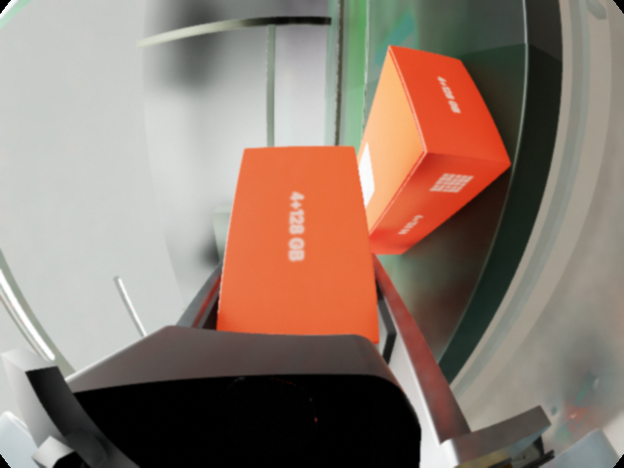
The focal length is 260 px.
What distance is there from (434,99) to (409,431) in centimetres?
14.5

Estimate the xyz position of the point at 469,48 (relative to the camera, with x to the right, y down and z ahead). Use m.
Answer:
(0.104, -0.122, 0.121)

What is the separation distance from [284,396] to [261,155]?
0.110 m

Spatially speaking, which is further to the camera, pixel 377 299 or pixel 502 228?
pixel 502 228

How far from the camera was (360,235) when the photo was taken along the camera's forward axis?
97 mm

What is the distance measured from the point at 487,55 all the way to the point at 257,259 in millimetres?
169

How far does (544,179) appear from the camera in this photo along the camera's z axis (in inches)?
4.10

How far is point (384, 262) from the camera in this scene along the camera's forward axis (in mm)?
338

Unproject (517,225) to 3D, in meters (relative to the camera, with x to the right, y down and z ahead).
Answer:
(0.116, -0.005, 0.117)

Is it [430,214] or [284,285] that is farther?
[430,214]

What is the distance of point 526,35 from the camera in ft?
0.231

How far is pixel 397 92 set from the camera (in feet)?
0.429

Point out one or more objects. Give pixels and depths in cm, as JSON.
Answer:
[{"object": "orange box", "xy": [396, 116], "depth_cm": 13.7}]

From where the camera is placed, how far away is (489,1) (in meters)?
0.085

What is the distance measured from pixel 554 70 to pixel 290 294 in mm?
171

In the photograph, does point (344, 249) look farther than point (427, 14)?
No

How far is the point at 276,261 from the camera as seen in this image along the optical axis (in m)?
0.092

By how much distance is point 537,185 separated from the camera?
0.106 m
